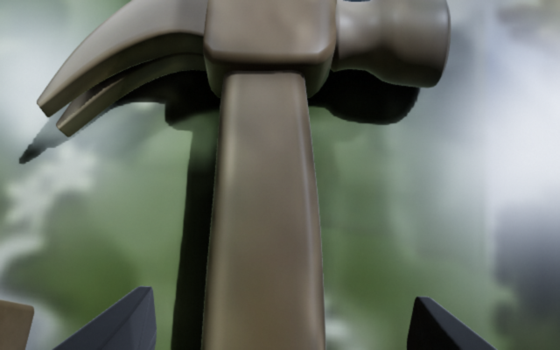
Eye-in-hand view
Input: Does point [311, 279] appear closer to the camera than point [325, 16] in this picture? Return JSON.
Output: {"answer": true}
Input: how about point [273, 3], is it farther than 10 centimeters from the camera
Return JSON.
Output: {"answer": true}
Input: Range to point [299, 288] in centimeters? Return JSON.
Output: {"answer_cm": 13.6}
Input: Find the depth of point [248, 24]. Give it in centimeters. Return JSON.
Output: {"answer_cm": 15.5}
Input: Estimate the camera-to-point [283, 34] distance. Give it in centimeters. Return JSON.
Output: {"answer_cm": 15.4}
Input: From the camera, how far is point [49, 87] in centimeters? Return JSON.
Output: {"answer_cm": 15.3}
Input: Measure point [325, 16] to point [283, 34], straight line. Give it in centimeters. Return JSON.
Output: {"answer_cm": 1.4}
